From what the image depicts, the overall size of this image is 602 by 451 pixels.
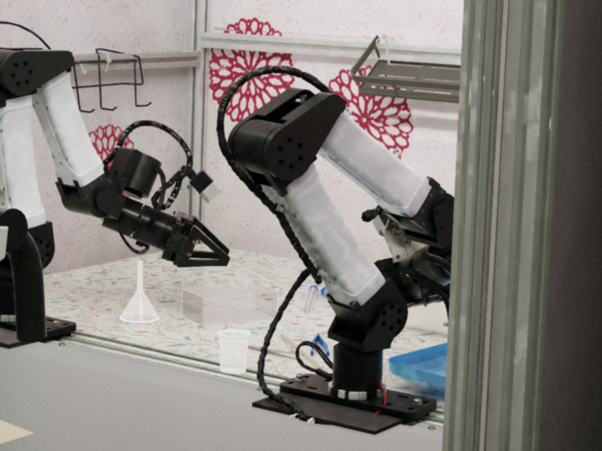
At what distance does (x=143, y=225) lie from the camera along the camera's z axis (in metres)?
2.380

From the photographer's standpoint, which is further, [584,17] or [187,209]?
[187,209]

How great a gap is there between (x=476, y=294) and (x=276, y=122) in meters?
0.451

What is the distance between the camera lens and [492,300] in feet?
4.920

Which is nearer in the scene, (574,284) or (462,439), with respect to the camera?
(462,439)

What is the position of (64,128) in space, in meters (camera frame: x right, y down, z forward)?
(-0.349, -0.144, 2.269)

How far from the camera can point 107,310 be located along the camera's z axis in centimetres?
242.1

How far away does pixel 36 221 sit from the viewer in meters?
2.248

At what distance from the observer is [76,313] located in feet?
7.854

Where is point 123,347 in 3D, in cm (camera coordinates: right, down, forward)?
(-25.5, 17.6, 220.3)

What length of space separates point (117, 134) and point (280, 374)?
37.21 inches

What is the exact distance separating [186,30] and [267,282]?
608 mm

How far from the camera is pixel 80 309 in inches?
95.23

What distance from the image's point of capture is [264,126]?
1.782 m

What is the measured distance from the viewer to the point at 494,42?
146.3 centimetres

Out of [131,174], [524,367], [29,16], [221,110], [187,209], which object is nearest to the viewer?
[524,367]

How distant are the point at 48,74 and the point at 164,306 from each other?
45.4cm

